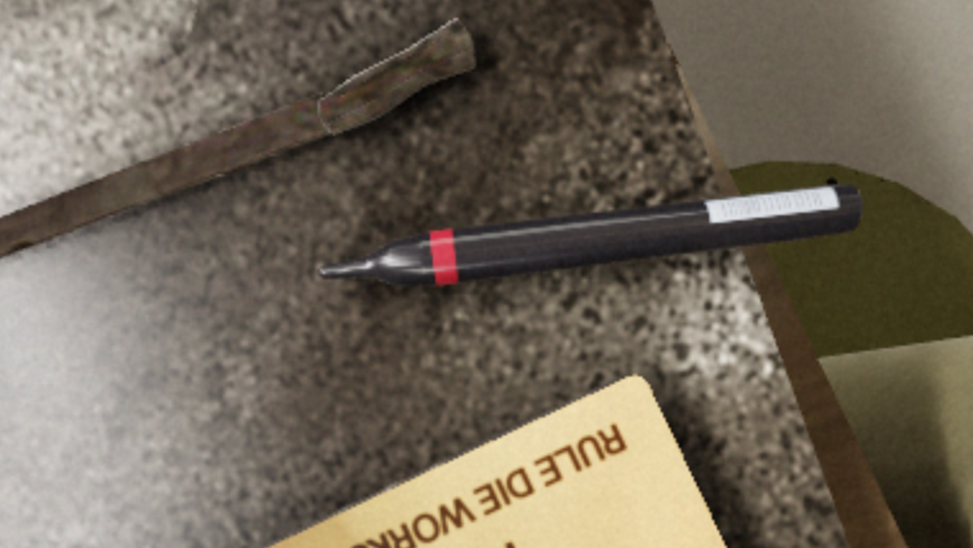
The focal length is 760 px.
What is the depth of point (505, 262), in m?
0.173
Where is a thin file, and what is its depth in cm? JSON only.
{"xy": [446, 49], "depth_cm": 17.5}
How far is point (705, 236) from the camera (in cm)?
17.3
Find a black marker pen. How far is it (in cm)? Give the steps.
Pixel: (439, 262)
Edge pixels: (318, 271), (862, 208)
Apparent span = sqrt((862 - 318)^2 + (271 - 208)^2) = 548 px
Physical span: about 12.4 cm
Distance from the camera = focal length * physical span / apparent span = 760 * 12.4 / 548 = 17.2 cm
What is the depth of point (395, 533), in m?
0.164
